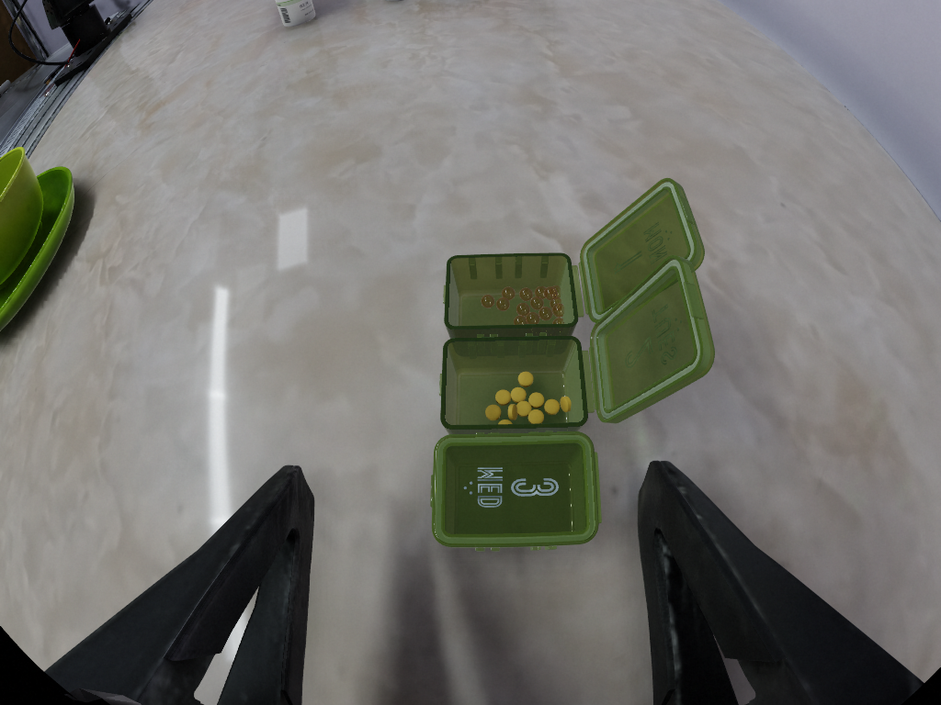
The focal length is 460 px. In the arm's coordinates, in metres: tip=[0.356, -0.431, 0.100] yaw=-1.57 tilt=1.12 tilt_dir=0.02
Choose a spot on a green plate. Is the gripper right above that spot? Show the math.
Green plate: pixel (54, 203)
Going straight down, the gripper lands at: (476, 493)
Gap right in the image ≈ -0.306 m
Gap up in the image ≈ 0.182 m
Image right, in the arm's axes = (cos(yaw), sin(yaw)) = (cos(-1.57), sin(-1.57)) = (0.001, -1.000)
Image up, in the arm's axes = (-sin(yaw), cos(yaw)) = (1.000, 0.001)
Move = gap right × image right + gap up × image up = -0.306 × (0.001, -1.000) + 0.182 × (1.000, 0.001) = (0.182, 0.306) m
Goal = tip + move = (0.356, -0.431) + (0.182, 0.306) = (0.538, -0.125) m
Distance to move = √(0.182² + 0.306²) = 0.356 m
Lined up (within 0.02 m)? 0.356 ≥ 0.02, so no
